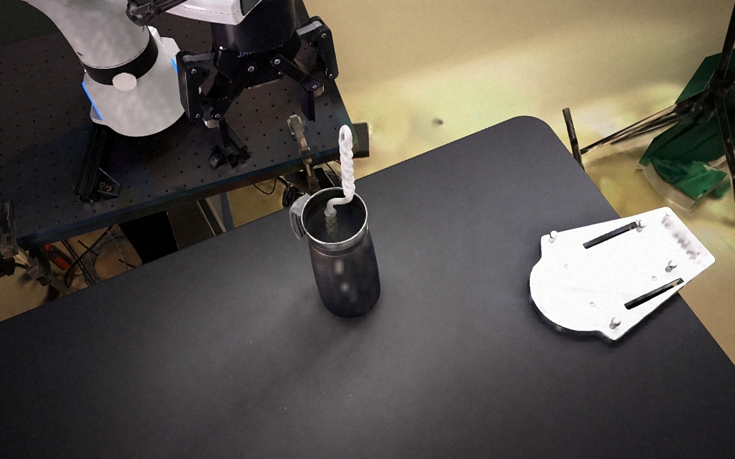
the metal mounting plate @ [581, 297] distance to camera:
91 cm.
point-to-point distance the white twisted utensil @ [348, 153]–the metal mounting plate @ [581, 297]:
44 cm.
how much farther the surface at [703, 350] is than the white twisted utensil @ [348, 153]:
17 cm.
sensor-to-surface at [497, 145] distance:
108 cm.
